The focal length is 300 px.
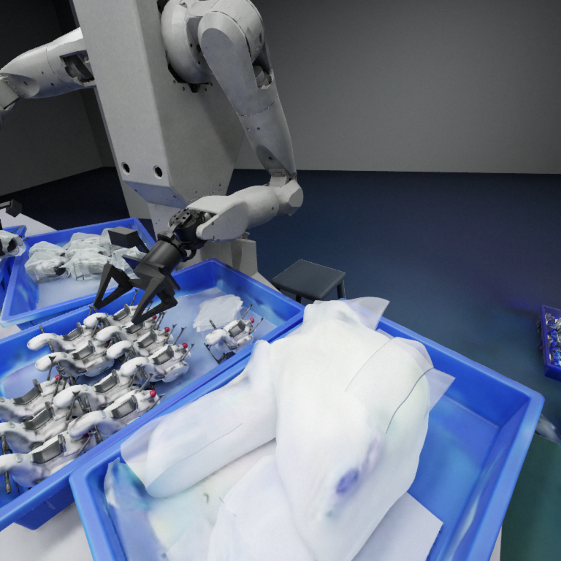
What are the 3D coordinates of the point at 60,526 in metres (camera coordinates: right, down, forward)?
(-0.292, 0.326, 0.392)

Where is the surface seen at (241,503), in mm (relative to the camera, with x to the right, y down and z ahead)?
(-47, 267, 355)

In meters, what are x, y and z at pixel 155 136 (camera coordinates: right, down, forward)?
(-0.288, -0.332, 0.685)

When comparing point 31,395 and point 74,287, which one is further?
point 74,287

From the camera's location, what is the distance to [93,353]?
57.7 cm

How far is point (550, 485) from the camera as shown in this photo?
42.7 centimetres

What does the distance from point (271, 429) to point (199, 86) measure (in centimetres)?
79.8

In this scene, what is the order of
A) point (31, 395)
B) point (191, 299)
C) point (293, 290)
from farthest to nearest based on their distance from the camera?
point (293, 290), point (191, 299), point (31, 395)

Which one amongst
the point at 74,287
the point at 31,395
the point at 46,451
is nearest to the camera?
the point at 46,451

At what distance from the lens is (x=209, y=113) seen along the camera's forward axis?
2.605ft

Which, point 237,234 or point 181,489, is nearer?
point 181,489

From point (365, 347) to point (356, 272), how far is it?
190.3cm

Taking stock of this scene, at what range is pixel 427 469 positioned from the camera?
1.457 feet

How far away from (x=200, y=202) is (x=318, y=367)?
1.472 ft

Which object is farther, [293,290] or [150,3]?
[293,290]

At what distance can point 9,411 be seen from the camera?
0.460 m

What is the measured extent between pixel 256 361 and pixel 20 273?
77.0 centimetres

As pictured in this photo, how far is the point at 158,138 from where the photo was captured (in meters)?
0.684

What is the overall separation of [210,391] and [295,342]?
6.12 inches

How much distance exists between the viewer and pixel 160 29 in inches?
24.40

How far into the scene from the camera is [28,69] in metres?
0.833

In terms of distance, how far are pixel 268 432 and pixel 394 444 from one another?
19.7 cm

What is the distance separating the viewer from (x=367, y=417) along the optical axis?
0.351 metres
